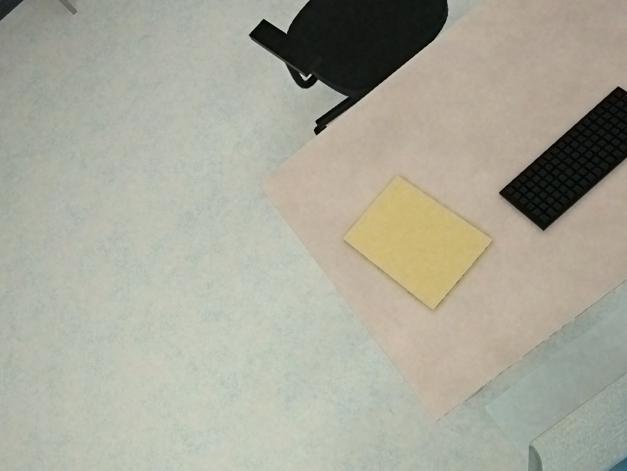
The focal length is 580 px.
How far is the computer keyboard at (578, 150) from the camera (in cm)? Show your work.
Actual span ≈ 13.2 cm
Edge pixels: (564, 134), (603, 178)
Span in pixels = √((603 - 564)² + (178 - 134)²) = 59 px
Depth = focal length × actual span / span in pixels = 580 × 13.2 / 59 = 129.8 cm
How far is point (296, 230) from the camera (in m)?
1.50
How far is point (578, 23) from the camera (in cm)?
141.4
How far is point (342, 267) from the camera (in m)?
1.42
